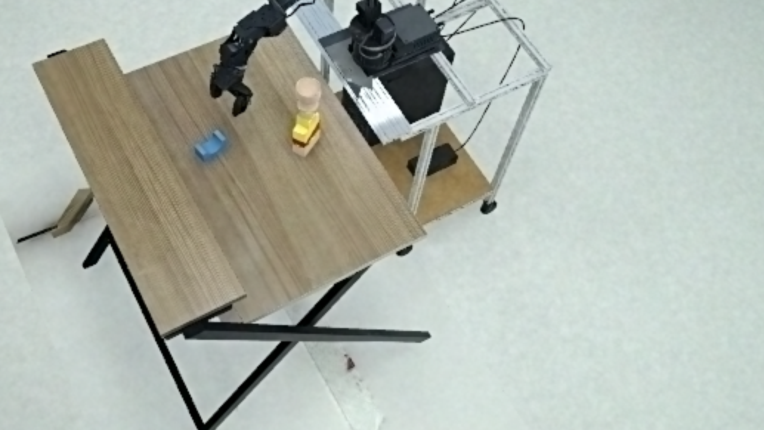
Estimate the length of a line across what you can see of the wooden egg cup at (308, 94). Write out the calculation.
Actual size ≈ 7.1 cm
Opposite edges: (308, 76), (308, 113)
Apparent size = 113 − 76 = 37 px
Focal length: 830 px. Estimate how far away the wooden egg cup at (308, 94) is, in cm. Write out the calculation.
Depth = focal length × actual size / apparent size = 830 × 7.1 / 37 = 159.3 cm
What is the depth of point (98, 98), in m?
1.607
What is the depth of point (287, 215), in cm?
166.0
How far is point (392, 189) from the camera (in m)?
1.708
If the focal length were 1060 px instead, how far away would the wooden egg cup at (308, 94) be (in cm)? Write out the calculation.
Depth = focal length × actual size / apparent size = 1060 × 7.1 / 37 = 203.4 cm
